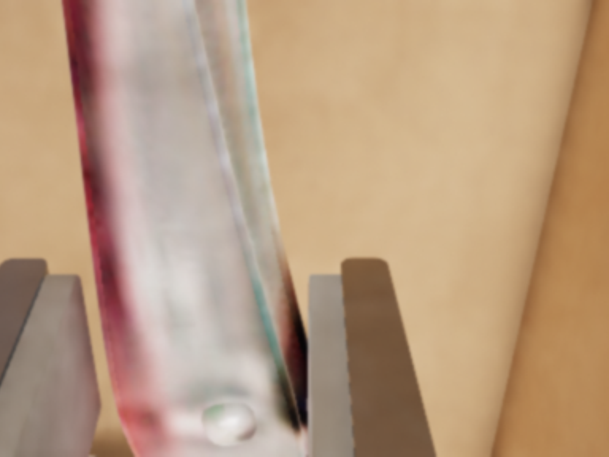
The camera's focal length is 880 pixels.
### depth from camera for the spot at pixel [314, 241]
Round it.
33 cm.

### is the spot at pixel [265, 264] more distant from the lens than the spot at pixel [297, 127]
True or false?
False.

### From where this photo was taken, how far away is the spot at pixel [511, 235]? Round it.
34 cm.

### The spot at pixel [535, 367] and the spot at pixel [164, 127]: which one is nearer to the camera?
The spot at pixel [164, 127].

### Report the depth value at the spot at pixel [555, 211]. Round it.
33 cm.

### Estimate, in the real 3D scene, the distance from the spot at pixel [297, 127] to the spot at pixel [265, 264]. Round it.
23 cm.

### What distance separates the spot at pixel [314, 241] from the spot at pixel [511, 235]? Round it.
8 cm.

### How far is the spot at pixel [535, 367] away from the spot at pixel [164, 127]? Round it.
29 cm.

